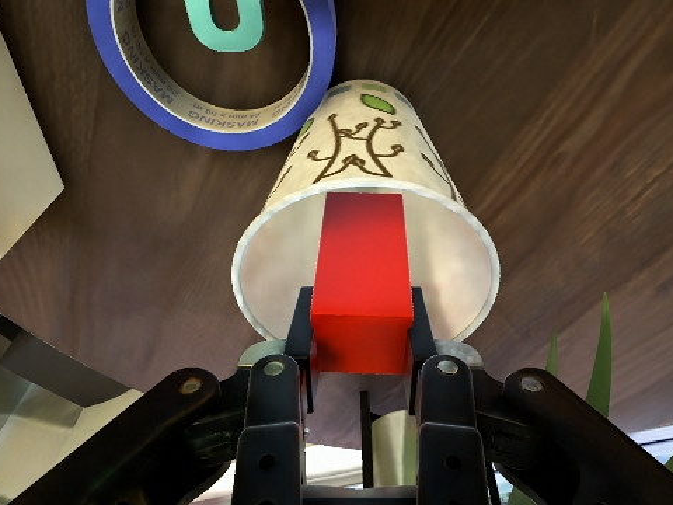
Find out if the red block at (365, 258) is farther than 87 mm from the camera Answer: Yes.
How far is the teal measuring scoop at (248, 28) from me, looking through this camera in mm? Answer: 135
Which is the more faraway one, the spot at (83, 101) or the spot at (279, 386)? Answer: spot at (83, 101)
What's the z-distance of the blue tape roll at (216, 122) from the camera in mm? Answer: 215
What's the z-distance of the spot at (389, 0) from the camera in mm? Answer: 192
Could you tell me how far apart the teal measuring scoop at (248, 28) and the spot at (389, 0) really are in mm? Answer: 86
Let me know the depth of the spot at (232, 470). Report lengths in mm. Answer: 954
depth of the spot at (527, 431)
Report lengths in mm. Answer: 99
